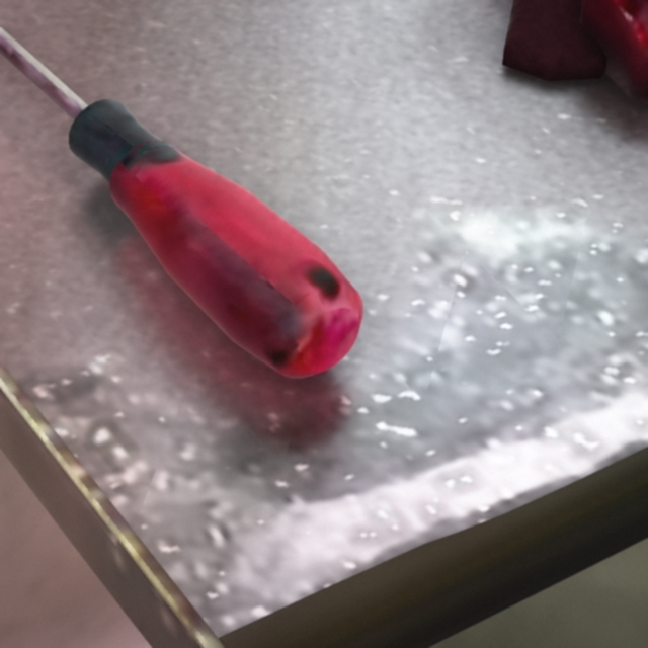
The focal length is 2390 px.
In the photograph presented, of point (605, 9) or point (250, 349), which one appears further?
point (605, 9)

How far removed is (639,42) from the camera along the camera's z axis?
2.051 ft

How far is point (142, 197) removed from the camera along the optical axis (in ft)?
1.87

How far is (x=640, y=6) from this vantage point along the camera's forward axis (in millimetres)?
628

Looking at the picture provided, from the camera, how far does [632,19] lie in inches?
24.69

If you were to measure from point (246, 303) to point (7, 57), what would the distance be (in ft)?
0.41

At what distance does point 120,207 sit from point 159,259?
0.073ft

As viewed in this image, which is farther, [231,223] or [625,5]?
[625,5]

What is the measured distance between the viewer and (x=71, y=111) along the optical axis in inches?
23.74

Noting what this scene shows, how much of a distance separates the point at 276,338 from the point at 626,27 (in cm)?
15.4

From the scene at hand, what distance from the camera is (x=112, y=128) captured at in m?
0.59

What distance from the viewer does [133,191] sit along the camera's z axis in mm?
573

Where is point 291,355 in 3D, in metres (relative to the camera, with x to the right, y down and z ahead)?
(-0.007, 0.007, 0.537)

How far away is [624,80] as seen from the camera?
63.8 centimetres

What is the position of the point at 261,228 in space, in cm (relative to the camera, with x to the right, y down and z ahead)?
(-1.4, -2.2, 54.9)

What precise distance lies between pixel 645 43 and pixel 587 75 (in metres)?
0.02
